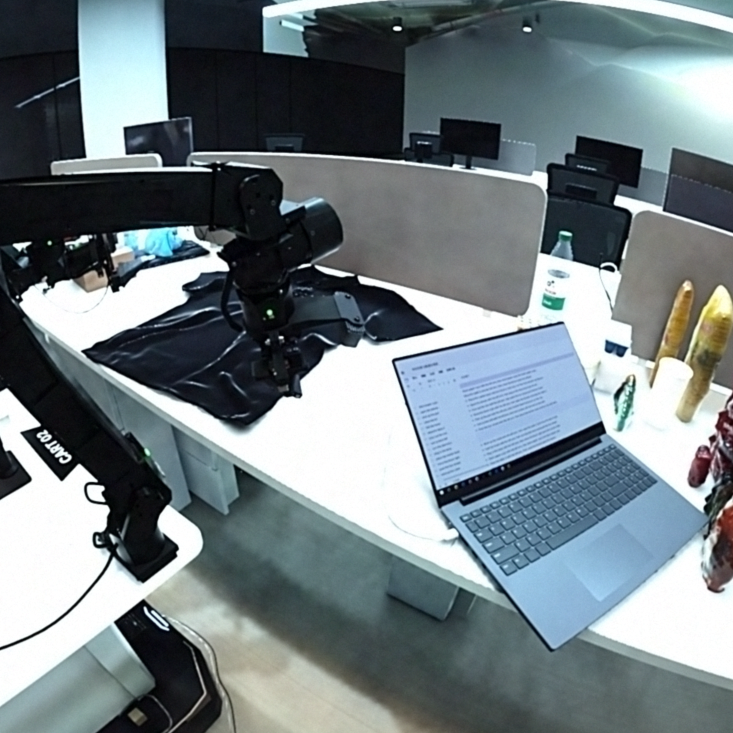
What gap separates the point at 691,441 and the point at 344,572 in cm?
101.8

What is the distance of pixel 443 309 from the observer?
3.740 feet

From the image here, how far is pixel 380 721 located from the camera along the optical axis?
0.906 meters

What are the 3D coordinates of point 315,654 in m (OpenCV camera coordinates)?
(-0.122, 0.767, 1.063)

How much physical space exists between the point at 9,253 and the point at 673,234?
1272 mm

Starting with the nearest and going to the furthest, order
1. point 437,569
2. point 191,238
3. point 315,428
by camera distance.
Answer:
point 437,569, point 315,428, point 191,238

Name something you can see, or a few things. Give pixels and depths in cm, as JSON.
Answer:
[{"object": "clear water bottle", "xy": [551, 311], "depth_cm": 108.6}, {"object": "white cylindrical container", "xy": [668, 393], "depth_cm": 69.7}, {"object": "red snack bag", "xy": [728, 440], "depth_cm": 59.3}, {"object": "laptop", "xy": [601, 533], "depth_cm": 52.6}, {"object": "yellow snack bag", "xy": [721, 323], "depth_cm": 64.9}]

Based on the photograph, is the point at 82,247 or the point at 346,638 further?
the point at 346,638

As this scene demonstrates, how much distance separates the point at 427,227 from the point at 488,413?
0.605 meters

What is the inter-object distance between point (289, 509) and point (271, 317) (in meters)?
1.196

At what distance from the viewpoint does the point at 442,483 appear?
0.584m

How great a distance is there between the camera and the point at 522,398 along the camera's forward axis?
67.1cm

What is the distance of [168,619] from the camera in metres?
1.090

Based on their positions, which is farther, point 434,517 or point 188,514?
point 188,514

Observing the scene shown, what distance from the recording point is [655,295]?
855 mm

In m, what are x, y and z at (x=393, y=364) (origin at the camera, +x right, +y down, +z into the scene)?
(0.036, -0.003, 0.619)

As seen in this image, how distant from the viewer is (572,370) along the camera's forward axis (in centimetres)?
72.5

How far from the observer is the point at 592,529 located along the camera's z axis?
532 millimetres
